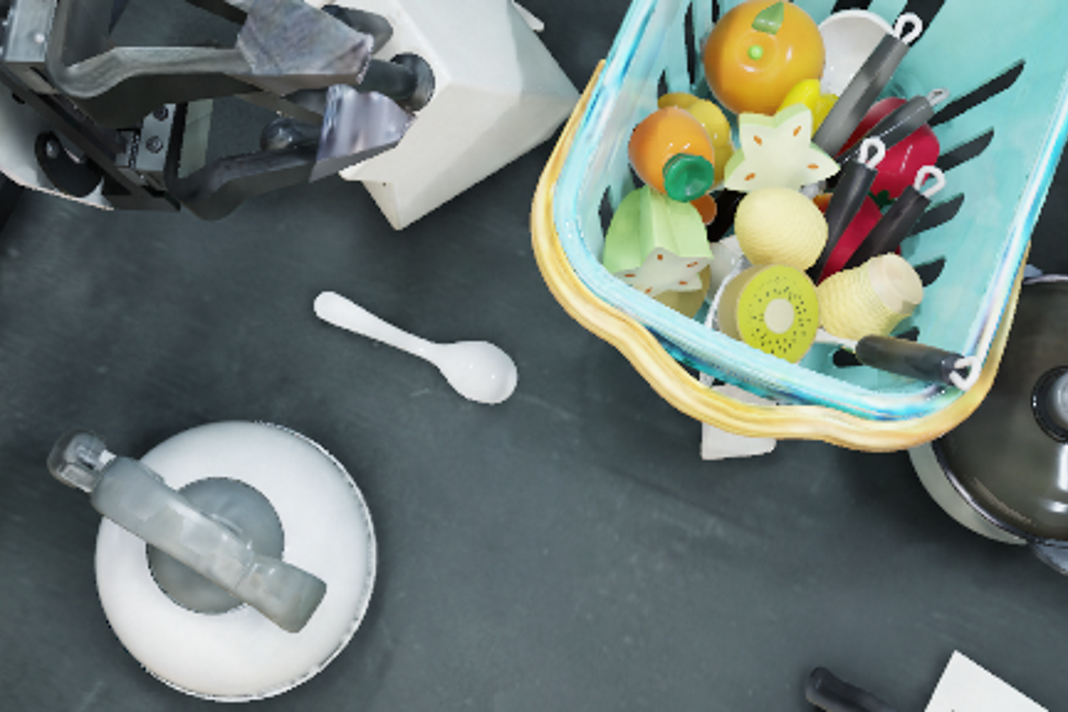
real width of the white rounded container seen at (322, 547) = 121 mm
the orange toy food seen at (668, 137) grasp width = 44 mm
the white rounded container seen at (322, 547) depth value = 569 mm
